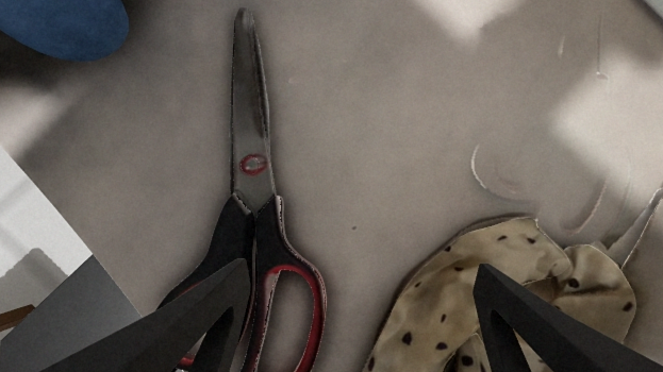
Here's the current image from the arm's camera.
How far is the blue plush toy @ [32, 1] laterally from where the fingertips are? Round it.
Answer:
Approximately 12 centimeters left.
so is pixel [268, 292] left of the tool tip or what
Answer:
Yep.
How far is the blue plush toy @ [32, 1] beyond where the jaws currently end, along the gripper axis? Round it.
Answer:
Roughly 5 centimeters.
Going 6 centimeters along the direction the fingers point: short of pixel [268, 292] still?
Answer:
Nope.
